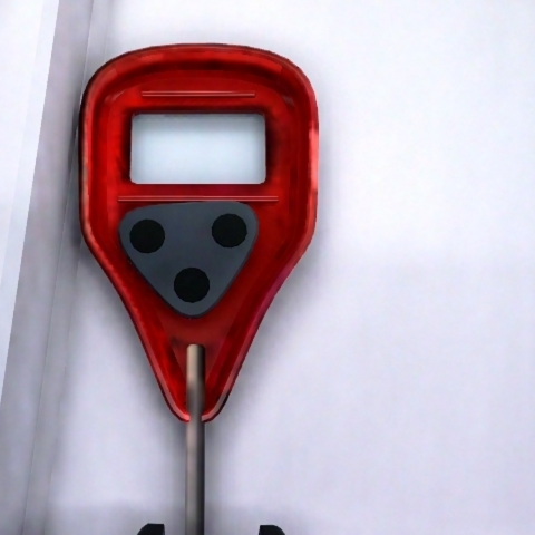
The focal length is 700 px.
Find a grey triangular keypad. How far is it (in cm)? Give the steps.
Pixel: (177, 265)
Opposite edges: (146, 284), (230, 200)
Span in the image = sqrt((230 - 146)**2 + (284 - 200)**2) = 119 px
Actual span ~ 2.2 cm
Depth = focal length * actual span / span in the image = 700 * 2.2 / 119 = 12.9 cm
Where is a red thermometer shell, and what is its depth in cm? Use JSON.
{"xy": [263, 125], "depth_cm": 13.4}
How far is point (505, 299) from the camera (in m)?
0.127
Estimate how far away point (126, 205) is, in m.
0.130
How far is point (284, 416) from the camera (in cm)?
12.3
